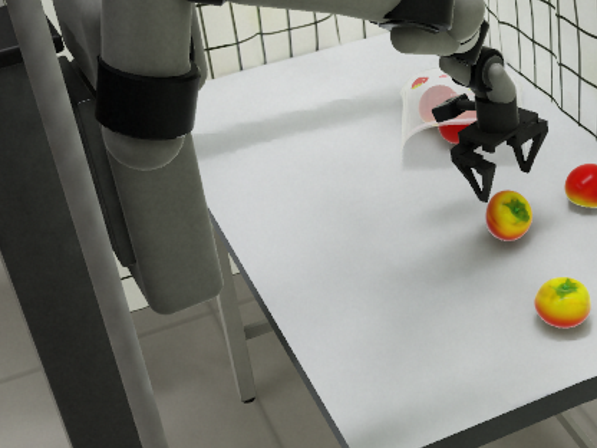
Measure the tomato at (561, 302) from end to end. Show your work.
Actual size: about 7.4 cm
Opposite edges: (533, 302), (590, 302)
Apparent size = 590 - 533 = 57 px
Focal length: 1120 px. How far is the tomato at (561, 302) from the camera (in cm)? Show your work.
Depth = focal length * actual size / apparent size = 1120 * 7.4 / 57 = 145.4 cm
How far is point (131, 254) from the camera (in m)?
1.297
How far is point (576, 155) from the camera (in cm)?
179.1
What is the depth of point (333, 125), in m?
1.892
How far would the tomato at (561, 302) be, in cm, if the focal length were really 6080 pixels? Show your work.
Depth = focal length * actual size / apparent size = 6080 * 7.4 / 57 = 789.3 cm
